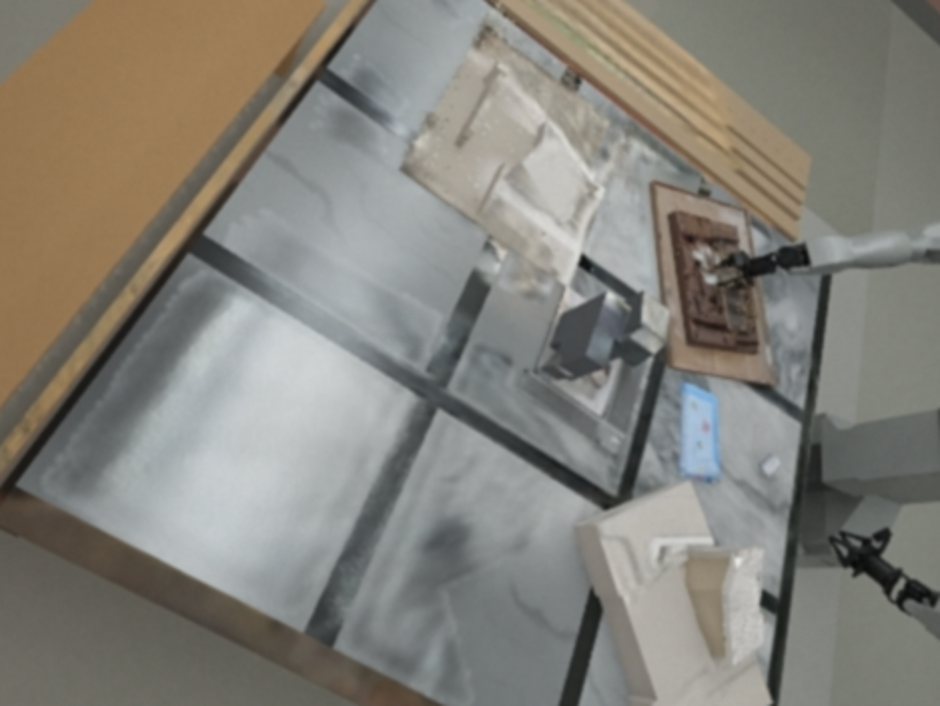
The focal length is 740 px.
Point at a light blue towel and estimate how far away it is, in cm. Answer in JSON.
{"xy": [704, 444], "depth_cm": 210.6}
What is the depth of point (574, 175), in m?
2.24
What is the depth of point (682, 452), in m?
2.07
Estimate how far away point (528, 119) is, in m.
2.26
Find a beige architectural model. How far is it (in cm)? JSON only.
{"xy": [700, 646], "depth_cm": 178.2}
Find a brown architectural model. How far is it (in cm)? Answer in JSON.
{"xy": [708, 303], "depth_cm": 228.6}
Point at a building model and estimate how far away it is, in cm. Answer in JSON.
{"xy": [578, 339], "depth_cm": 186.2}
